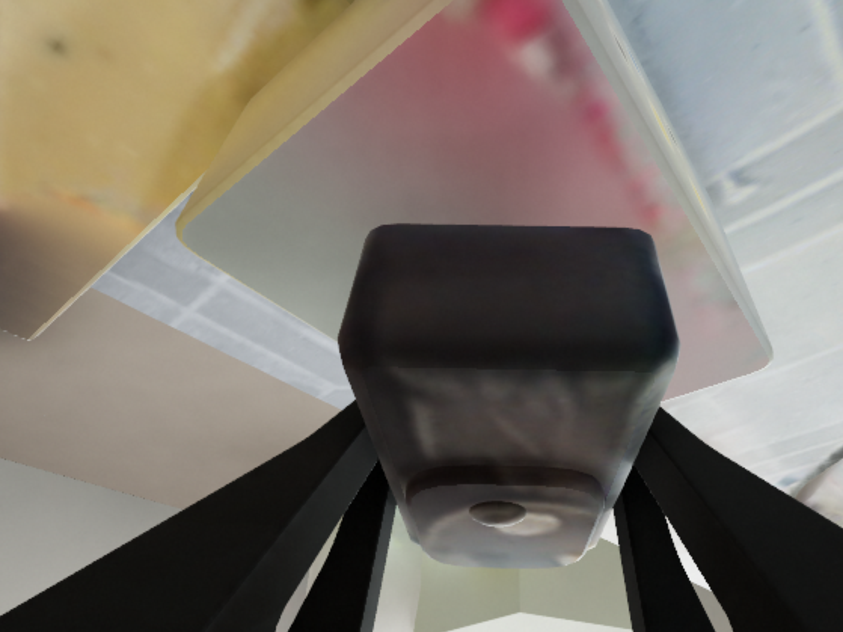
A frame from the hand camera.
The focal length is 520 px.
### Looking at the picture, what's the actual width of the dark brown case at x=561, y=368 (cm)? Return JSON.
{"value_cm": 4.3}

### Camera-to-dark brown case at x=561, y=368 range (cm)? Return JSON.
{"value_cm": 6.8}

